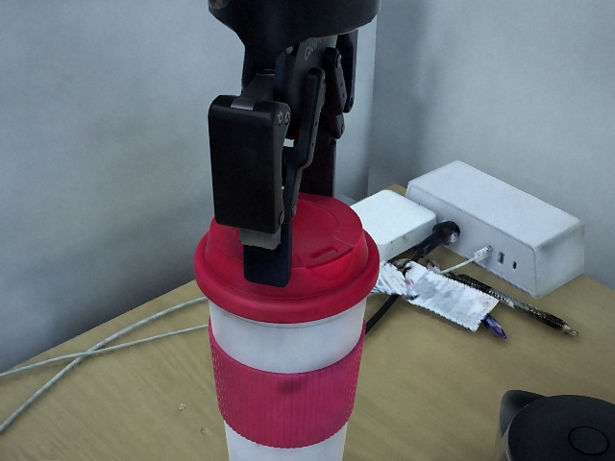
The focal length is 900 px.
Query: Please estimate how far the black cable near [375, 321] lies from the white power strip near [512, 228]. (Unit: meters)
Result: Around 0.170 m, point to point.
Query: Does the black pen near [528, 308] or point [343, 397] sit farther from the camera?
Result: The black pen near [528, 308] is the more distant one.
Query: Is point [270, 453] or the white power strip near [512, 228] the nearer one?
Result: It's point [270, 453].
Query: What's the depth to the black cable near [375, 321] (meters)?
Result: About 0.825 m from the camera.
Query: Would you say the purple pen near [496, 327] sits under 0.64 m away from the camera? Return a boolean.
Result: False
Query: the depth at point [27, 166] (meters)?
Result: 0.741 m.
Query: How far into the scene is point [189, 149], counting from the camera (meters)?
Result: Looks like 0.856 m.
